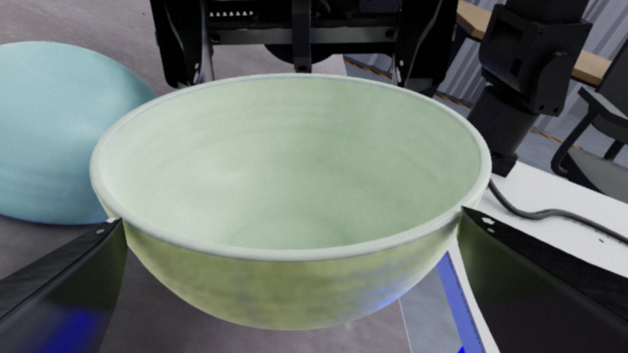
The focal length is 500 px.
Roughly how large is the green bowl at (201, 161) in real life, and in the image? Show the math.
Real span ≈ 10.6 cm
Edge pixels: (100, 201), (479, 201)
Span in the image = 479 - 100 = 379 px
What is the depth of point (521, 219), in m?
0.457
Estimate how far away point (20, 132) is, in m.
0.233
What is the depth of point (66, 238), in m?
0.246
